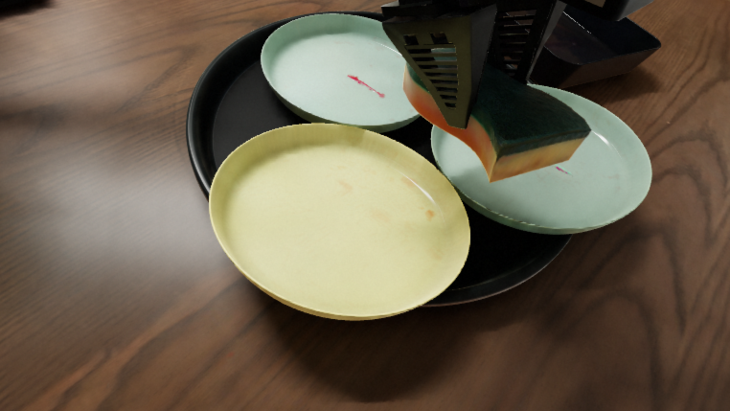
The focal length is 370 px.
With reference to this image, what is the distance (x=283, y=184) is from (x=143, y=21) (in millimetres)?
284

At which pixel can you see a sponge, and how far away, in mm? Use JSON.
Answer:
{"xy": [521, 128], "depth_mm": 218}

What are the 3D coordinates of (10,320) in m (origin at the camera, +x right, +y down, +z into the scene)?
(-0.213, 0.069, 0.223)

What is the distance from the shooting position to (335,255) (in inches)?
9.97

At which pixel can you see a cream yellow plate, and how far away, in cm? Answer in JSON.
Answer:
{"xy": [295, 200], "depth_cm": 28.0}

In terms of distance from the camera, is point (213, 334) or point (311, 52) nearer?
point (213, 334)

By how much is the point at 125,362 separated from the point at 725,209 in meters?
0.540

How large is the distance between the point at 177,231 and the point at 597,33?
1.989 ft

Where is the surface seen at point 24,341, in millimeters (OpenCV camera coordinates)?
(-199, 80, 218)

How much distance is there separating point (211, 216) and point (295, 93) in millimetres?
186

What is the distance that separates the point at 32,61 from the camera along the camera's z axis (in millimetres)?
347

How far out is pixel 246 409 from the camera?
0.216 metres

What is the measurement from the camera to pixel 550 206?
313mm

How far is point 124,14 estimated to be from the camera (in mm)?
410

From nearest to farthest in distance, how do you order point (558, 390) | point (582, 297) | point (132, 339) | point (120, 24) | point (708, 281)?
point (132, 339)
point (558, 390)
point (582, 297)
point (708, 281)
point (120, 24)

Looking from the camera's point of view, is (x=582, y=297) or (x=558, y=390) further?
(x=582, y=297)

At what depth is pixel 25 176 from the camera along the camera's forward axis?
0.914 feet

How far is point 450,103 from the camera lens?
24.4 centimetres

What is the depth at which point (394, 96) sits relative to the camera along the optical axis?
0.391 meters
